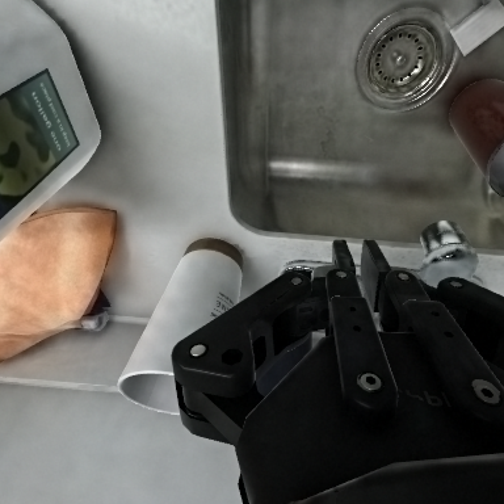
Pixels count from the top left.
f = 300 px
From the wrist cam's viewpoint, getting the tool on the small white block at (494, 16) means going up.
The horizontal offset in the image from the tool tip to the sink drain strainer is 9.4 centimeters to the right.
Horizontally, the small white block is offset from the gripper to the right.
With respect to the gripper tips, the lateral displacement of the surface at (120, 491) is 22.4 centimeters to the left.
The approach-axis offset between the TCP and the small white block is 23.8 centimeters.
The up/down move of the end effector in its own frame that lines it up with the sink drain strainer is 14.5 centimeters up.
The sink drain strainer lies ahead of the gripper tips, along the gripper axis, by 29.1 centimeters.
